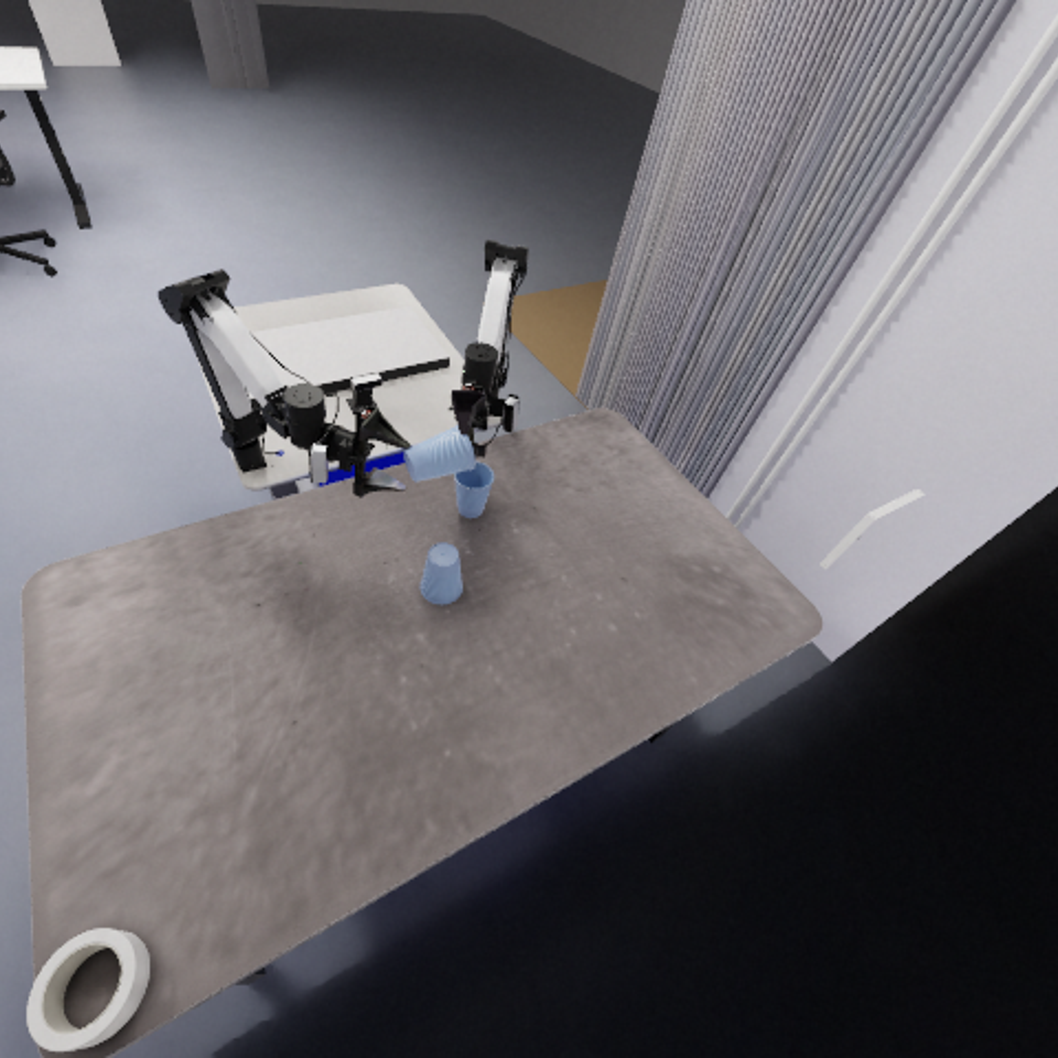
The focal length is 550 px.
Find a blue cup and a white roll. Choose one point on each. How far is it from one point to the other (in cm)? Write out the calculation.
Blue cup: at (437, 591), depth ~ 102.4 cm
White roll: at (137, 968), depth ~ 64.3 cm
Gap across the image ~ 51.0 cm
Depth gap = 102.4 - 64.3 = 38.1 cm
Distance = sqrt(gap across the image**2 + depth gap**2) = sqrt(51.0**2 + 38.1**2) = 63.7 cm
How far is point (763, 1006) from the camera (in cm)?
130.3
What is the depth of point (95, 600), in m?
0.98
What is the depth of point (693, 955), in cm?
135.2
